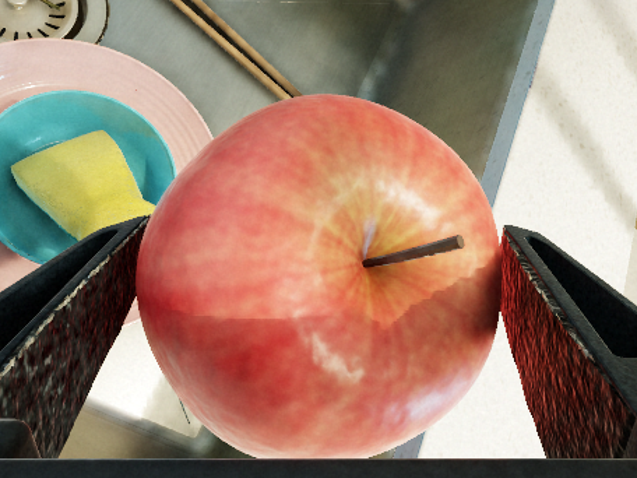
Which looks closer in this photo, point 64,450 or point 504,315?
point 504,315

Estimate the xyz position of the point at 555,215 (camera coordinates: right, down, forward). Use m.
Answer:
(0.125, -0.012, 0.280)

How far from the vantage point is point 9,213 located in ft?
1.159

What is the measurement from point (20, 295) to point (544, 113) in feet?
0.904

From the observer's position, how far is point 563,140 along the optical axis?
294 mm

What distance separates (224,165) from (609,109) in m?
0.306

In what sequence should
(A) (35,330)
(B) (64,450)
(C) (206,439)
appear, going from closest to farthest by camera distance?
(A) (35,330) < (B) (64,450) < (C) (206,439)

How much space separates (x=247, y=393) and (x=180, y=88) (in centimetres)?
38.7

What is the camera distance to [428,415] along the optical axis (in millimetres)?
93

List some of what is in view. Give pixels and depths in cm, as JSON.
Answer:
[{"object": "red apple", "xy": [362, 302], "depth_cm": 8.9}]

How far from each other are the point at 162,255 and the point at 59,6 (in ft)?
1.334

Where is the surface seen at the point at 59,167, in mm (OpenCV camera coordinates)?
(-159, -45, 340)

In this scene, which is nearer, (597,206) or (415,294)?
(415,294)

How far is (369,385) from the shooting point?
0.085 metres

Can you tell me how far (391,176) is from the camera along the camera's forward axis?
93 mm

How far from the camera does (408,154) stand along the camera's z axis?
0.095 metres

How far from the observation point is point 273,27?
18.71 inches

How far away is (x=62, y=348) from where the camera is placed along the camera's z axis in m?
0.084
